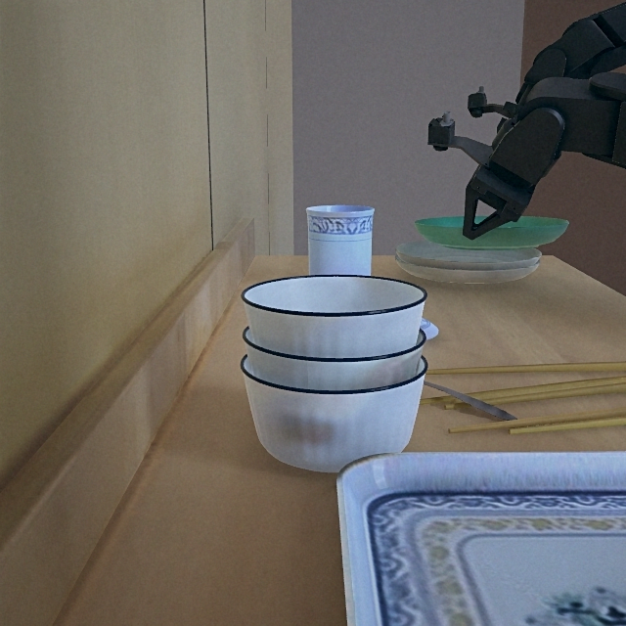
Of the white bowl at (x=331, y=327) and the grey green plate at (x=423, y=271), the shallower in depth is the white bowl.
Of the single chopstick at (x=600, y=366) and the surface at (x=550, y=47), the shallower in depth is the single chopstick at (x=600, y=366).
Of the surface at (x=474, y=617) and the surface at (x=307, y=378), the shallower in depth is the surface at (x=474, y=617).
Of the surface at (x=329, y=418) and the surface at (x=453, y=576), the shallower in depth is the surface at (x=453, y=576).
